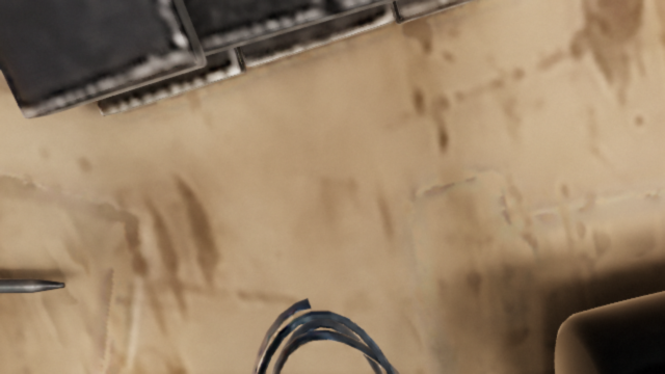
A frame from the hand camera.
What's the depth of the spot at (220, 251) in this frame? About 178 millimetres.
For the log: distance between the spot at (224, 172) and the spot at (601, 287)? Somewhere around 118 millimetres.
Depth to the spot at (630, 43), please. Close to 166 millimetres.
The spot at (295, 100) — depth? I'd estimate 169 millimetres.
